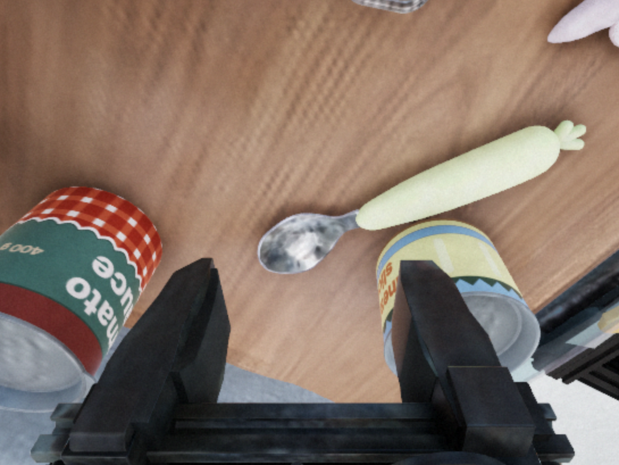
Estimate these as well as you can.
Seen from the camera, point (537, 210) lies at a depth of 19.0 centimetres.
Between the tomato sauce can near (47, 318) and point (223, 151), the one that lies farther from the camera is point (223, 151).
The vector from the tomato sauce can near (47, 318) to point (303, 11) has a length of 14.4 centimetres.
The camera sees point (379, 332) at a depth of 24.8 centimetres.
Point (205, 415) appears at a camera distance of 8.0 centimetres.
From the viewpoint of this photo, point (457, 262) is 16.6 centimetres away.
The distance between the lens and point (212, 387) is 9.7 centimetres.
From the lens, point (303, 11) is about 14.9 centimetres away.
